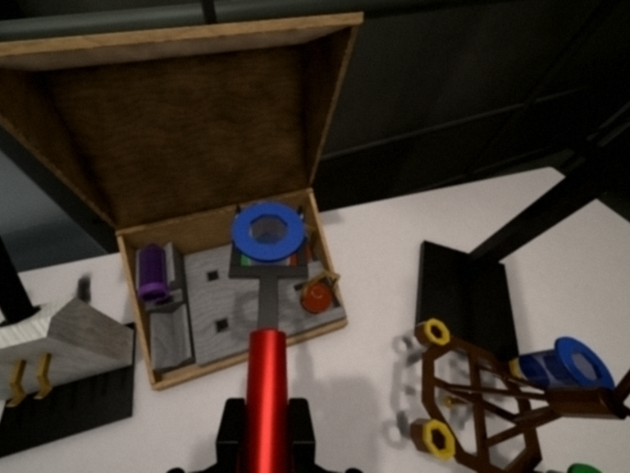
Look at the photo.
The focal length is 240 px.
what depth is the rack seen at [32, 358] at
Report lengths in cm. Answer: About 15.2 centimeters.
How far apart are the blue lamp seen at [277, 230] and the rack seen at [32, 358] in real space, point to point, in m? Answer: Straight line: 0.221 meters.
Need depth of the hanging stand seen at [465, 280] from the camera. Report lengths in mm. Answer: Its depth is about 380 millimeters.
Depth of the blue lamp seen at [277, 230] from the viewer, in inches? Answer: Approximately 6.4 inches.
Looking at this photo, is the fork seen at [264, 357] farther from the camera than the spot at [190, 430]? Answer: no
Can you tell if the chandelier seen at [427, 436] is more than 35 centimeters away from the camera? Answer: no
